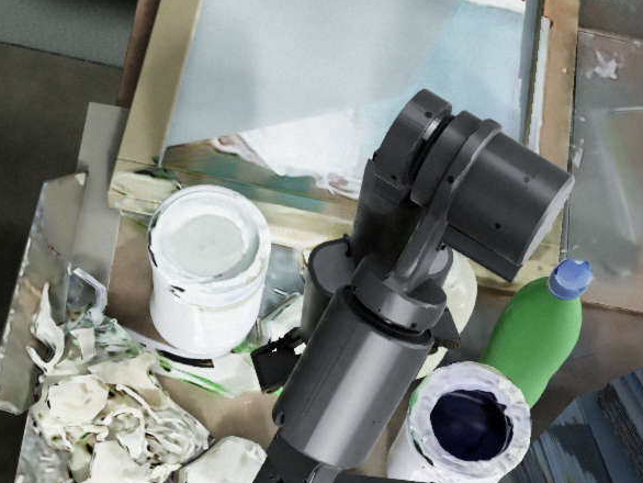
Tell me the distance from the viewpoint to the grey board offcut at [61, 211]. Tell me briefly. 1.40 m, roughly.
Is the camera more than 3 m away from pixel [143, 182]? no
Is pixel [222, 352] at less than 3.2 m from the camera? yes
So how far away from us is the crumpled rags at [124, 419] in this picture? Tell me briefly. Roughly 1.30 m from the viewpoint.
